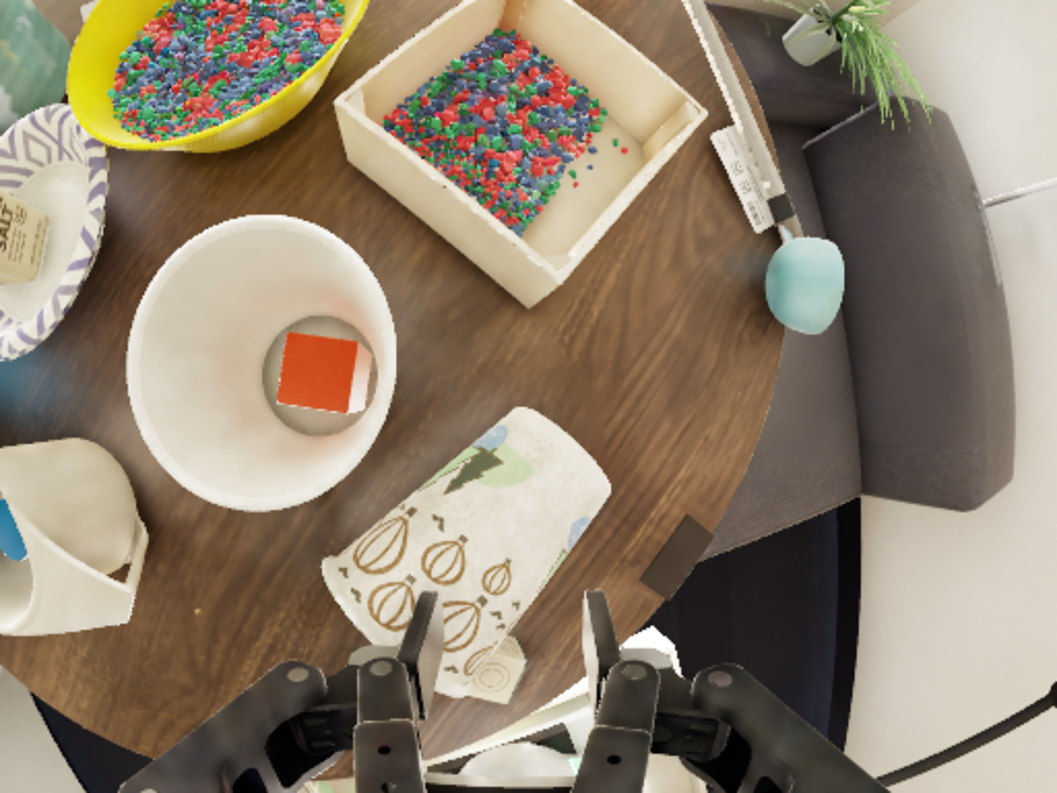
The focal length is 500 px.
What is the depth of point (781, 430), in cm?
104.6
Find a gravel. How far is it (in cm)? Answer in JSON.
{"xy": [500, 87], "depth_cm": 25.0}
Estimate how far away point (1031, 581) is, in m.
0.760
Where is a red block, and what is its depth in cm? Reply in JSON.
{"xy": [345, 383], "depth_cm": 18.1}
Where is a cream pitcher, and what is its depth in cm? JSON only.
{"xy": [85, 494], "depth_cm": 16.8}
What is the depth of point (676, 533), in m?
0.283
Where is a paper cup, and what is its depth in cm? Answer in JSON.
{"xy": [285, 455], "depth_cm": 18.8}
